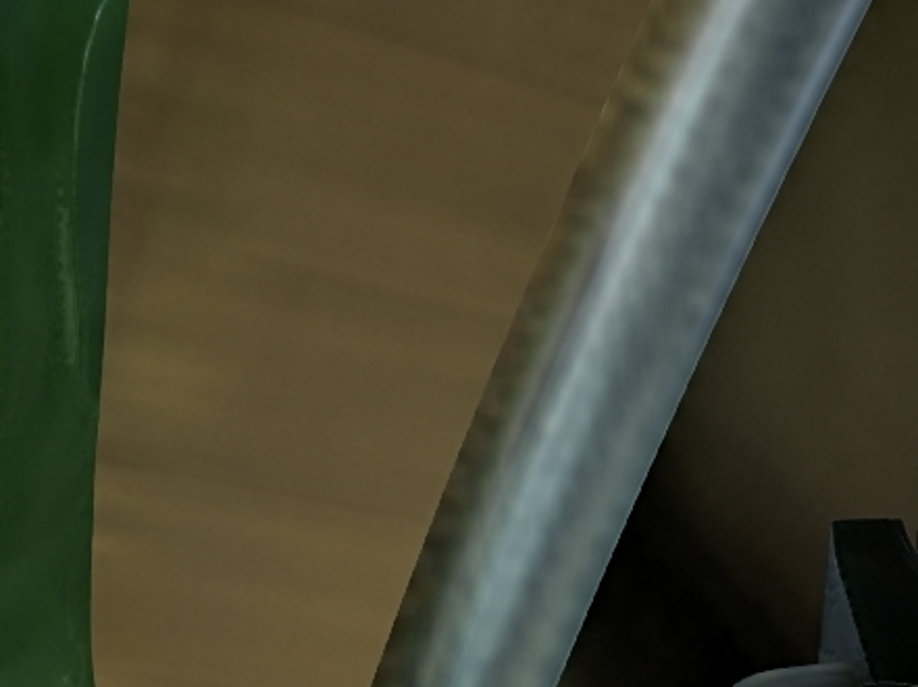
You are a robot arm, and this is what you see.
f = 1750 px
The point at (754, 529): how far in front of the fingers, along the direction the hand points? Use m. Just the number.

0.113

